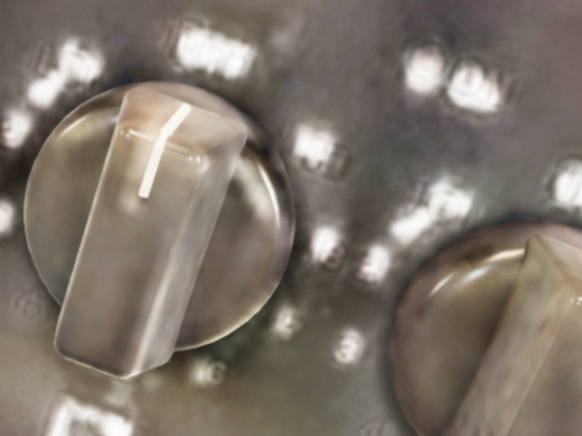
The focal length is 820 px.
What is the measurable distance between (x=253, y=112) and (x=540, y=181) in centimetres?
5.4

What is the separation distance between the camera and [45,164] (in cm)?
14.4

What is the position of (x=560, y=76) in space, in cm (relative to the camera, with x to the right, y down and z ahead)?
(4.7, -2.5, 14.5)

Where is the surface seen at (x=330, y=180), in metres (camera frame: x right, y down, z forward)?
(0.007, -0.007, 0.152)

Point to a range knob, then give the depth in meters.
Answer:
(514, 311), 0.140 meters

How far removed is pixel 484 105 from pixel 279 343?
6.0 centimetres

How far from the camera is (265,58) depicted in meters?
0.148

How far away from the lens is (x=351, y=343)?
0.525 ft

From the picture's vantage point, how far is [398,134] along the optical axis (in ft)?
0.490

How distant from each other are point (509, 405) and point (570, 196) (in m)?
0.041

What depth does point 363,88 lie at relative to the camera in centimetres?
14.8

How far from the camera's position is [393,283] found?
0.156m

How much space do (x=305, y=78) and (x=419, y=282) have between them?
4.3 centimetres

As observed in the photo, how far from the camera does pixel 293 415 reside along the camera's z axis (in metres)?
0.165

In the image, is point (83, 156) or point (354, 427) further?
point (354, 427)

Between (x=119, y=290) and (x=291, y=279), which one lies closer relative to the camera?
(x=119, y=290)

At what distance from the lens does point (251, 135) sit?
0.472 feet

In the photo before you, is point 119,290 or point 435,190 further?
point 435,190
